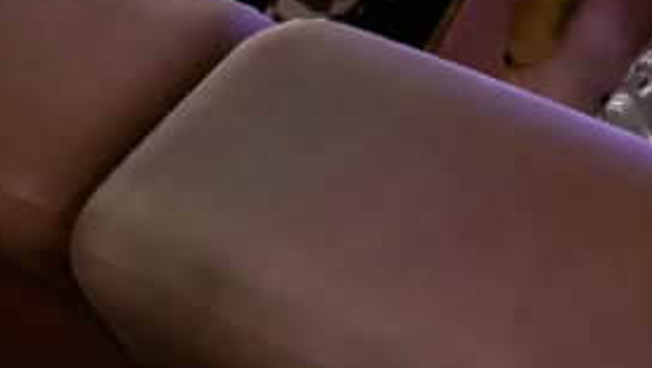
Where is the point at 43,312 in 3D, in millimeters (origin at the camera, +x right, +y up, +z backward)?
(-111, -50, -1034)

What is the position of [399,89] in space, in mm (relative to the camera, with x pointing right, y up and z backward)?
(27, 35, -961)

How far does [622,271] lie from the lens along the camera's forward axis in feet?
2.905

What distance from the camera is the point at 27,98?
99.2 centimetres

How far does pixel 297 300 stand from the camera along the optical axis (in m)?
0.902

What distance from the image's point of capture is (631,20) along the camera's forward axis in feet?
4.657

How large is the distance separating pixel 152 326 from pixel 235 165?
6.5 centimetres

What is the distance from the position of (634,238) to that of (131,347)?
20.8cm

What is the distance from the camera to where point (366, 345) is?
0.885 meters

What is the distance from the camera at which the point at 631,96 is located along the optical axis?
136.6cm

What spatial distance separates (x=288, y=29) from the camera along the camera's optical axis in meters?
0.997

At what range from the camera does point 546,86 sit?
134.7 centimetres

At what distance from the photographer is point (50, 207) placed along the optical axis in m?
0.960

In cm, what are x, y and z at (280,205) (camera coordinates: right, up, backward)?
(-1.6, -0.8, -93.2)

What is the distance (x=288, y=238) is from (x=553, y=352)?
11.0cm
